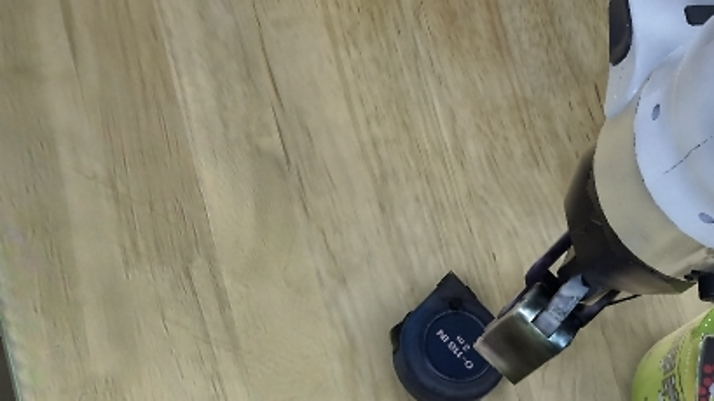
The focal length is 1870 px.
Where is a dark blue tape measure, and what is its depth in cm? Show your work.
Location: (435, 377)
Edge pixels: (408, 392), (490, 312)
Apparent size = sqrt((490 - 408)^2 + (392 - 312)^2) = 115 px
Physical size ≈ 6.2 cm
Depth = focal length * physical size / apparent size = 1870 * 6.2 / 115 = 100.8 cm
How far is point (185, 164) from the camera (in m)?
1.028
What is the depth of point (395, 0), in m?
1.081
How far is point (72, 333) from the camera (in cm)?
99.2
